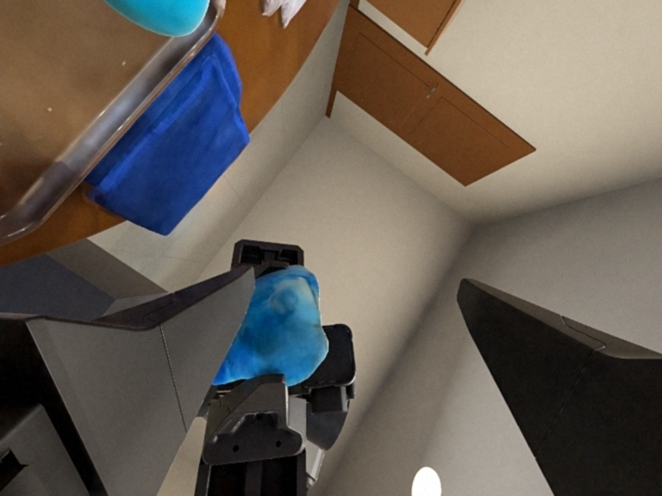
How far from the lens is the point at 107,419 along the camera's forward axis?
1.88 inches

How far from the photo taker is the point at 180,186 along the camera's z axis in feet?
0.838

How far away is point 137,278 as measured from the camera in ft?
1.374

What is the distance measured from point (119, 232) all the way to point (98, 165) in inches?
64.37

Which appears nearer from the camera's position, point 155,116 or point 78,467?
point 78,467

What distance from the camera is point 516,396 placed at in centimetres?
7.6

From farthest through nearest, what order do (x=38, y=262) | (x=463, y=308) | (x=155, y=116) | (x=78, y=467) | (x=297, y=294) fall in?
1. (x=38, y=262)
2. (x=155, y=116)
3. (x=297, y=294)
4. (x=463, y=308)
5. (x=78, y=467)

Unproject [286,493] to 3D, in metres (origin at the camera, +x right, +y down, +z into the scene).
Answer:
(-0.028, 0.155, 0.163)

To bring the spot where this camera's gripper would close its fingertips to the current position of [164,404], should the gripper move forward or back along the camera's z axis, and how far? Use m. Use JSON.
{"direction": "back", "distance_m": 0.048}

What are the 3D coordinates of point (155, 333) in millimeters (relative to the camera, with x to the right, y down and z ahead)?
(-38, 19, 57)

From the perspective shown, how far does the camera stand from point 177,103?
0.624 ft

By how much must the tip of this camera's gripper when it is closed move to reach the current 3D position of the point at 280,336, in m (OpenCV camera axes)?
(-0.033, 0.025, 0.009)

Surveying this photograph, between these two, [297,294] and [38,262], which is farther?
[38,262]

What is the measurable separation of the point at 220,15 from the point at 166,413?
8.85 inches

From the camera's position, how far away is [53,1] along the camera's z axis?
0.355 ft

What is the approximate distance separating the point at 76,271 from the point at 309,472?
407 millimetres

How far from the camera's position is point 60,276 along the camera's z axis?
308mm

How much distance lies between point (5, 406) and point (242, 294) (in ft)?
0.197

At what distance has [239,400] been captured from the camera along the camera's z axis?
126mm

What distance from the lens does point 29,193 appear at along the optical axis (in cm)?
14.5

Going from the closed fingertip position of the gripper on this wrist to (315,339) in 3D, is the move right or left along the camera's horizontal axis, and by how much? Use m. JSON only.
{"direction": "left", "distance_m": 0.018}

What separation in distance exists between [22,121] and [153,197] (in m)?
0.108

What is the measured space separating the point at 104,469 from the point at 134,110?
0.613ft

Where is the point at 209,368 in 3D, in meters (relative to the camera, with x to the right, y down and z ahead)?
(-0.037, 0.037, 0.080)

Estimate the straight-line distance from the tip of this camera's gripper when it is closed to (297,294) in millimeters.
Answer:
33

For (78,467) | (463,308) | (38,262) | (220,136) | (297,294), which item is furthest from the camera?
(38,262)
